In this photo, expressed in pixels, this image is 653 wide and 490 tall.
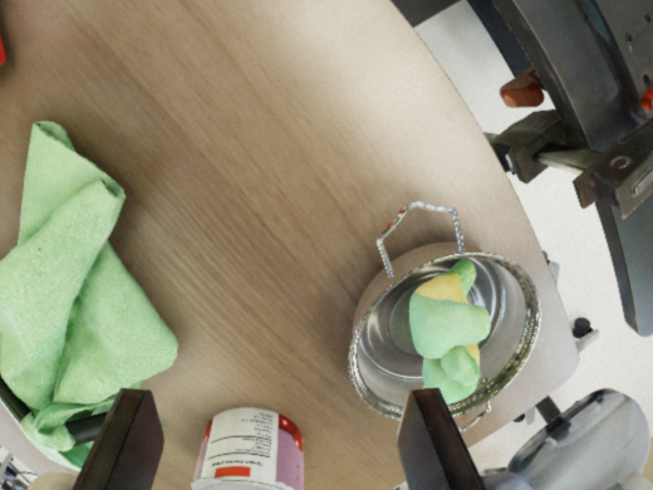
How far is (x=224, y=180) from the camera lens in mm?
161

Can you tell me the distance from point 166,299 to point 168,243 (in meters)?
0.03

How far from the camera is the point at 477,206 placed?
6.93 inches

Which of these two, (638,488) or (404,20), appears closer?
(404,20)

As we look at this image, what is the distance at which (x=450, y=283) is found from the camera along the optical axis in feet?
0.54

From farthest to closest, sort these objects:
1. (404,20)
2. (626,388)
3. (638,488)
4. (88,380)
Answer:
1. (626,388)
2. (638,488)
3. (88,380)
4. (404,20)

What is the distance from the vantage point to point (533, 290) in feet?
0.53

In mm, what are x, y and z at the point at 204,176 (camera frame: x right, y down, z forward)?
(-54, -31, 160)

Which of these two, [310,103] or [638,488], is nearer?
[310,103]

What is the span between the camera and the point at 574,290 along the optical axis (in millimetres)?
1068

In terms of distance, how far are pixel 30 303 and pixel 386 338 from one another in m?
0.18

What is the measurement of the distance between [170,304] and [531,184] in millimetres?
1005

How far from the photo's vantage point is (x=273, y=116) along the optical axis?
153 mm

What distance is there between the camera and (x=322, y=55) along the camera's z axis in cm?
14.6

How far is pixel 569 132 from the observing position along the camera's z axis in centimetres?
17.4

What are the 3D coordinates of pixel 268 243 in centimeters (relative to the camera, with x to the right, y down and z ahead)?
(-2.7, -0.1, 17.3)

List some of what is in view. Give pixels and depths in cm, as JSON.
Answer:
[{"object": "green yellow plush toy", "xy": [445, 336], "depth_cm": 14.6}, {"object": "purple container", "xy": [254, 452], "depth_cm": 17.8}, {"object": "green cloth", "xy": [64, 282], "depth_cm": 13.7}]

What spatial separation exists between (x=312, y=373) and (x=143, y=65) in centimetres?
17.9
